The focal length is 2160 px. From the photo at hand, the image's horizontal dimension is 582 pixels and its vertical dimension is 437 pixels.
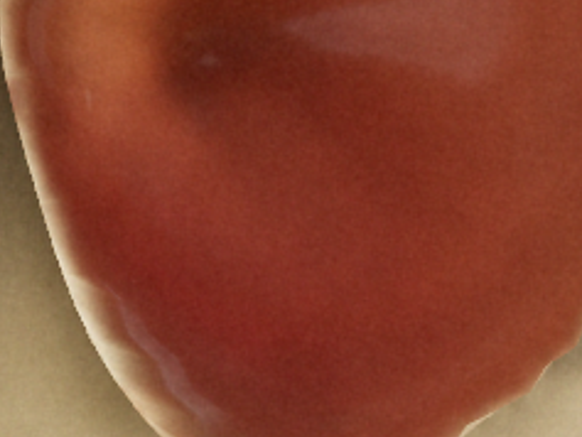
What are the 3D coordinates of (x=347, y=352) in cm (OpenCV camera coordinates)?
(0.3, 0.7, 10.8)

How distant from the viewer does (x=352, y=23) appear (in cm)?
10.7

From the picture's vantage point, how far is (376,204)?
0.11 meters

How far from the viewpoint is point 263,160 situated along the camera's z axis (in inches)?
4.32

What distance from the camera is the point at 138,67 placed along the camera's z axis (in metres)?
0.11

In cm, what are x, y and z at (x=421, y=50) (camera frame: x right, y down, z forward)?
(0.6, -0.8, 10.5)

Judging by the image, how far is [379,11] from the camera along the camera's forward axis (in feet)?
0.34

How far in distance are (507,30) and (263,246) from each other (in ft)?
0.06

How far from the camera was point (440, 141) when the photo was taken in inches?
4.18

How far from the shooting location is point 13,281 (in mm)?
129

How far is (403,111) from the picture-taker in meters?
0.11

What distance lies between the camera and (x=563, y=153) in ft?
0.34

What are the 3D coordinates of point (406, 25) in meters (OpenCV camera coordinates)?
(0.006, -0.009, 0.105)
